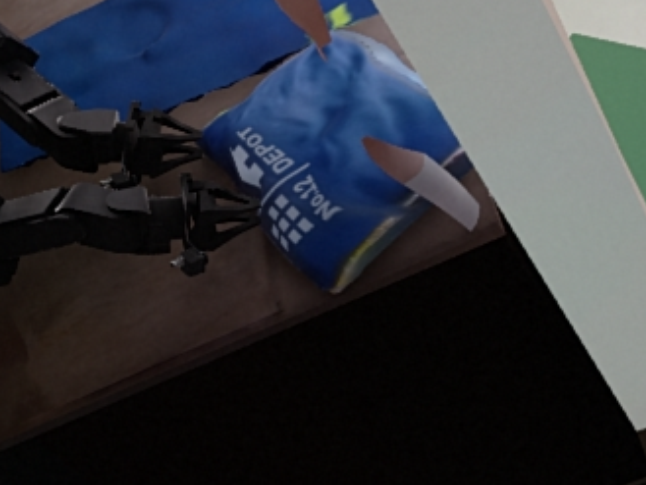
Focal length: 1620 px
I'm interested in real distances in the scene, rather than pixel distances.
The distance of the point at column 350, row 110 from the point at column 440, row 417 is about 1.6 ft.
The z-distance from the camera to the point at column 277, row 181 is 6.9 ft.
The direct distance between the point at column 228, row 67 and the point at column 273, row 130 works out to 0.7 ft.
